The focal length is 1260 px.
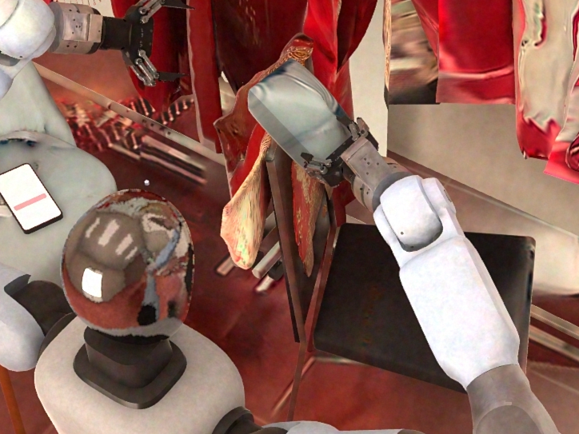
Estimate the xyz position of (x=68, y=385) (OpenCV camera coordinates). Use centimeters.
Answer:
(-28.4, 21.7, 161.2)

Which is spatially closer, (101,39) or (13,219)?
(101,39)

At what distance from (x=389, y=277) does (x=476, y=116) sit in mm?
735

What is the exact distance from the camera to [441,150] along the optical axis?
10.460 feet

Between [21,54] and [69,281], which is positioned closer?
[69,281]

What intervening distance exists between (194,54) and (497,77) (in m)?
0.676

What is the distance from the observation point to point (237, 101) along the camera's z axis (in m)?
2.268

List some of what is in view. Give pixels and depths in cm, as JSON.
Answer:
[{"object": "smartphone", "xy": [29, 201], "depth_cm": 253.8}]

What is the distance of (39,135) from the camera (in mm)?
2683

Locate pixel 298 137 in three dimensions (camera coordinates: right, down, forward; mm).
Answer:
(13, -116, 1824)

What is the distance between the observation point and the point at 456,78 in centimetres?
202.3

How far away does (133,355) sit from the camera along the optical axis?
1.559 m

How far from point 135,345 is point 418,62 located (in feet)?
2.708

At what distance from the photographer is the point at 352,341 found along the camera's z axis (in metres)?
2.343

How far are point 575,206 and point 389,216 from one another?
5.052 ft

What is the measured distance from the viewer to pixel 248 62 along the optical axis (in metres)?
2.414

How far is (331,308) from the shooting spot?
239.6 centimetres

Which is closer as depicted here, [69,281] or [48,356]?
[69,281]
